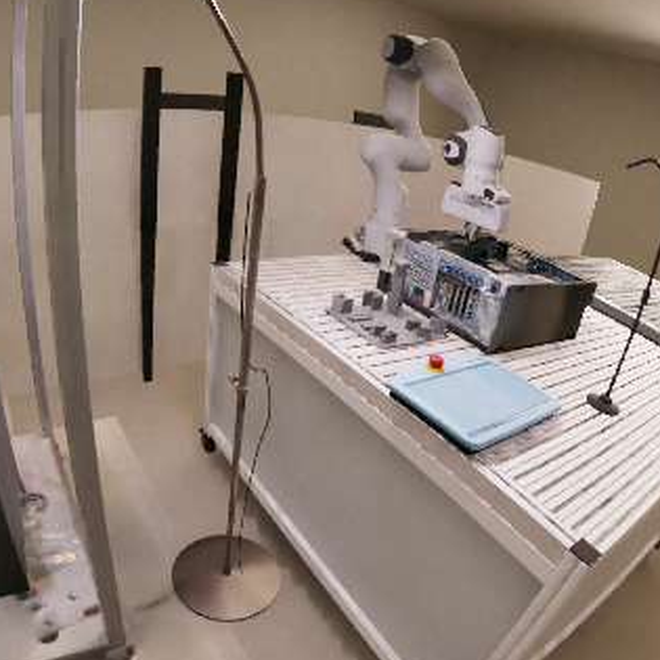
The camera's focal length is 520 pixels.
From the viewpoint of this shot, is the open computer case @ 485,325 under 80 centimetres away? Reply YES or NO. NO
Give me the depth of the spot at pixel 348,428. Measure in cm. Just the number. 103.2
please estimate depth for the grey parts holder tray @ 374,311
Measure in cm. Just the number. 125.0
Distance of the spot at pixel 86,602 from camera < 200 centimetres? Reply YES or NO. YES
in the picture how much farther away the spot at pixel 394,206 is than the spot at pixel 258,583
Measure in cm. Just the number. 37.6
